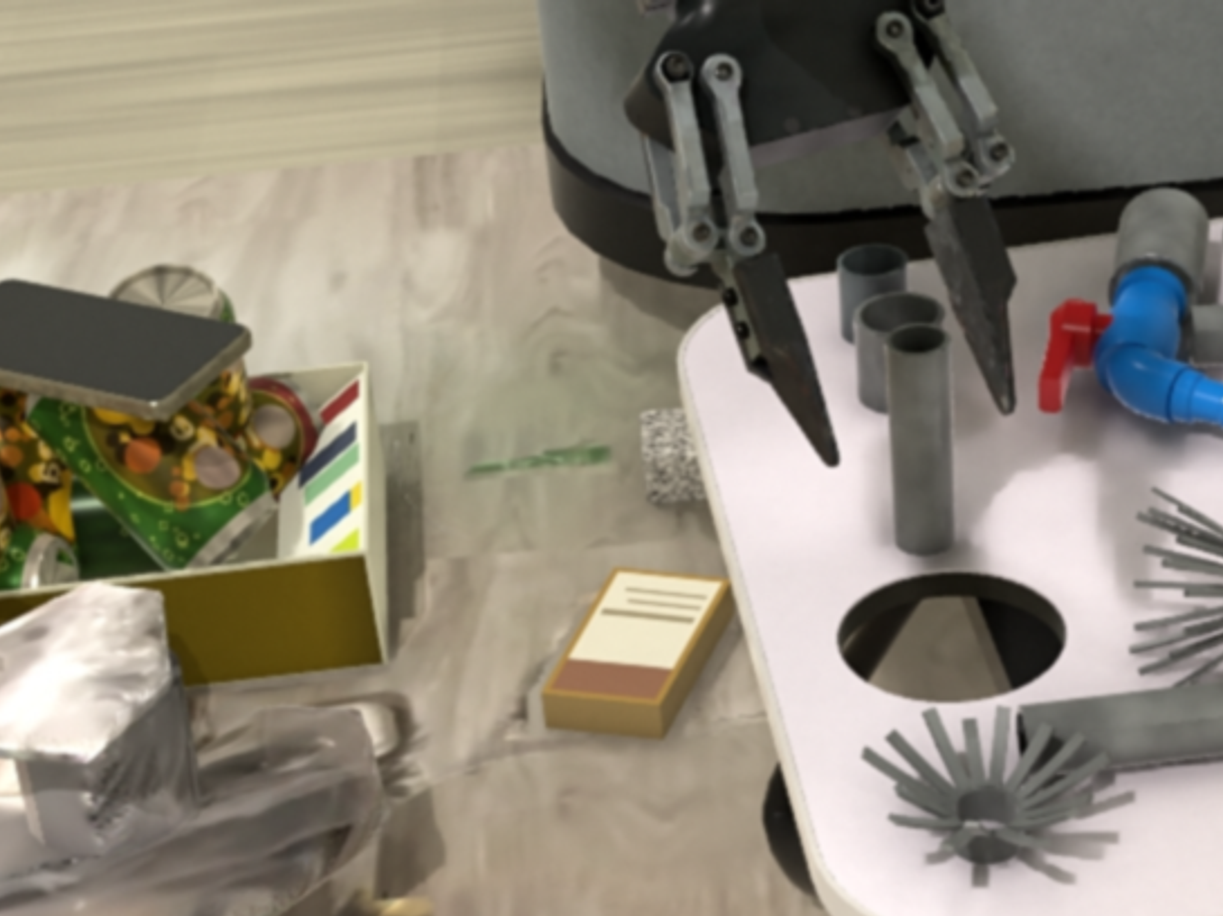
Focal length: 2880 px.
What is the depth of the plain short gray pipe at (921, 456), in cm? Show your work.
Real span ≈ 8.0 cm
Endpoints: (917, 323), (925, 556)
Span in pixels = sqrt((925 - 917)^2 + (556 - 323)^2) = 233 px
Depth = focal length * real span / span in pixels = 2880 * 8.0 / 233 = 98.9 cm
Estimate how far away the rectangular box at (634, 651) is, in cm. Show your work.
Real span ≈ 6.1 cm
Endpoints: (582, 622), (693, 684)
Span in pixels = sqrt((693 - 582)^2 + (684 - 622)^2) = 127 px
Depth = focal length * real span / span in pixels = 2880 * 6.1 / 127 = 138.3 cm
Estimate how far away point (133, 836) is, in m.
1.14
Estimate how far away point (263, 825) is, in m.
1.16
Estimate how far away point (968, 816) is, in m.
0.85
